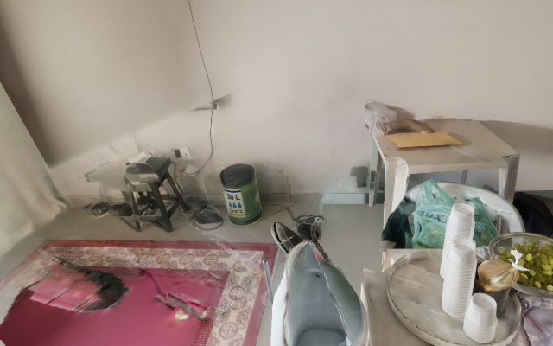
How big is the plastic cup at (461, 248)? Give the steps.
True size ≈ 8.8 cm
Edges: (461, 235), (461, 267)
Size in the image = 267 − 235 = 32 px
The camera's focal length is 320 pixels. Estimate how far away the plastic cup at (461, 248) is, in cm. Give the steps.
Distance = focal length × true size / size in the image = 320 × 8.8 / 32 = 88.0 cm
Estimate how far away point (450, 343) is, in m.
0.864
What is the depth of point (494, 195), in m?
1.443
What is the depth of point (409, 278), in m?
1.106
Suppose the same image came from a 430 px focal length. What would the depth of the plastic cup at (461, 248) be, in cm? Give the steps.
Distance = focal length × true size / size in the image = 430 × 8.8 / 32 = 118.3 cm
